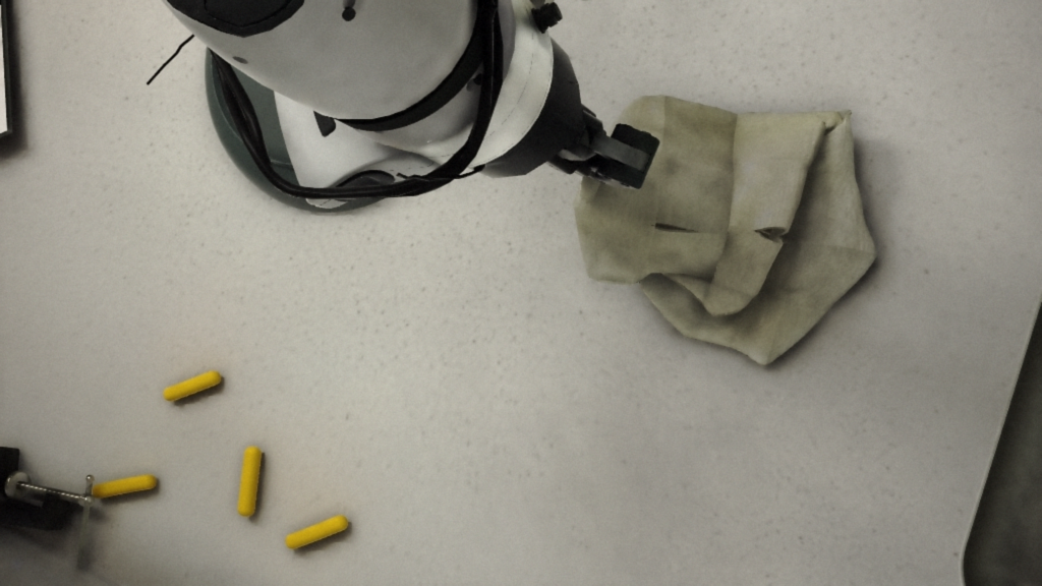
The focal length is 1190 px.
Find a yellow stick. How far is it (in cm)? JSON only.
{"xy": [250, 465], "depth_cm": 88.1}
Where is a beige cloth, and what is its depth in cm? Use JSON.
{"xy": [754, 220], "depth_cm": 70.4}
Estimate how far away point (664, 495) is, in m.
0.758
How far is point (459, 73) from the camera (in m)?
0.453
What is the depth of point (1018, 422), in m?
0.800
